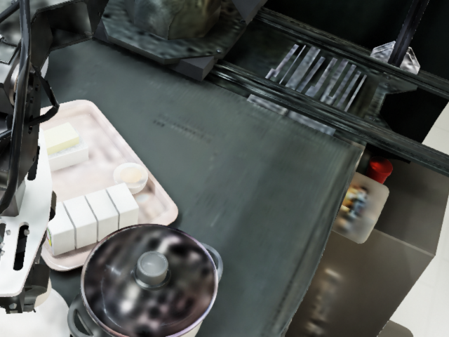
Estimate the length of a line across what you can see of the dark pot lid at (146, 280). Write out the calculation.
Real span ≈ 12.0 cm
Edge pixels: (80, 280), (218, 280)
Span in the image = 218 − 80 = 138 px
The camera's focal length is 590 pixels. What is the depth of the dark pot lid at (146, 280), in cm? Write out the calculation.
Depth = focal length × real span ÷ span in the image = 590 × 12.0 ÷ 138 = 51.3 cm
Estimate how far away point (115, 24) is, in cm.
80.8
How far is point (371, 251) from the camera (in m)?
1.006
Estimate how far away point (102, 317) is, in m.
0.488
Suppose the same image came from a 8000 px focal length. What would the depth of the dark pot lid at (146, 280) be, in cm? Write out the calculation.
Depth = focal length × real span ÷ span in the image = 8000 × 12.0 ÷ 138 = 695.7 cm
